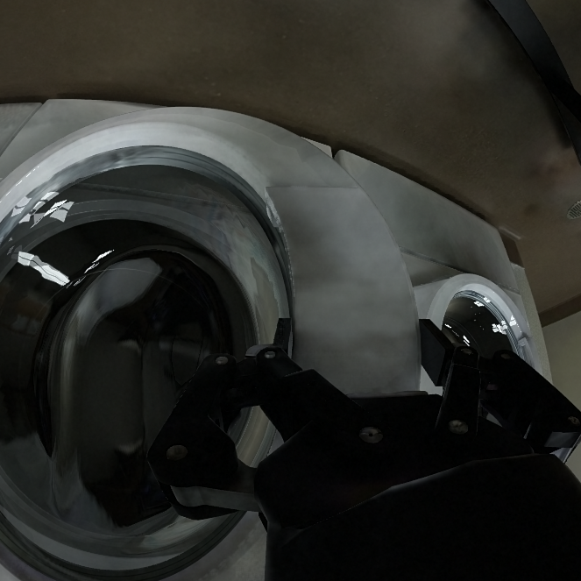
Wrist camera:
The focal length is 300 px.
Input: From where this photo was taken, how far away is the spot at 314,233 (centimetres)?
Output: 17.1 centimetres.
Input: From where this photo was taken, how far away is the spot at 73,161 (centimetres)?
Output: 25.9 centimetres.
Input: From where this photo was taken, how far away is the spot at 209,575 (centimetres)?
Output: 10.0 centimetres.
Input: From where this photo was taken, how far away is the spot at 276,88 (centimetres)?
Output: 54.2 centimetres.
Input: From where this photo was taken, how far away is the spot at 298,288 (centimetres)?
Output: 15.4 centimetres.
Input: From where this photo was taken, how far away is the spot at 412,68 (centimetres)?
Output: 47.1 centimetres.
